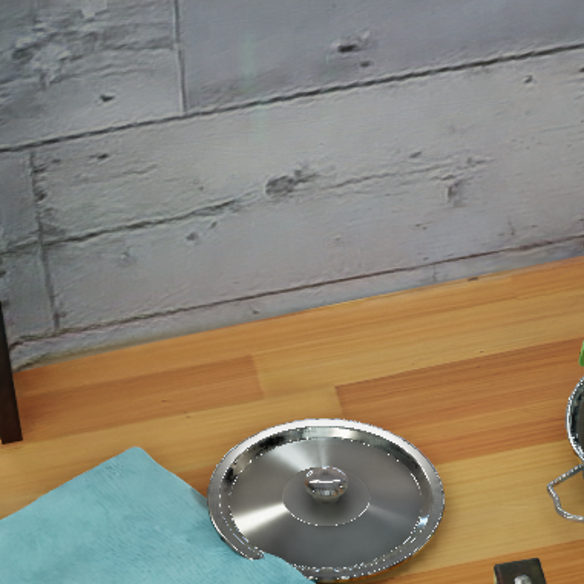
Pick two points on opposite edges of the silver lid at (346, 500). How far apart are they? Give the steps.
Actual size ≈ 9.9 cm
Edge pixels: (207, 500), (444, 500)
Size in pixels = 444 - 207 = 237 px
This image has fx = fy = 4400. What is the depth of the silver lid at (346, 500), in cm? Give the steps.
Depth = focal length × actual size / size in pixels = 4400 × 9.9 / 237 = 183.8 cm
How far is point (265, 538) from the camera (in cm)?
182.3
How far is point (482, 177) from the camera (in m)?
1.91
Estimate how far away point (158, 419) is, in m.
1.89
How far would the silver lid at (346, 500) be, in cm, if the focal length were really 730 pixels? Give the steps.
Depth = focal length × actual size / size in pixels = 730 × 9.9 / 237 = 30.5 cm
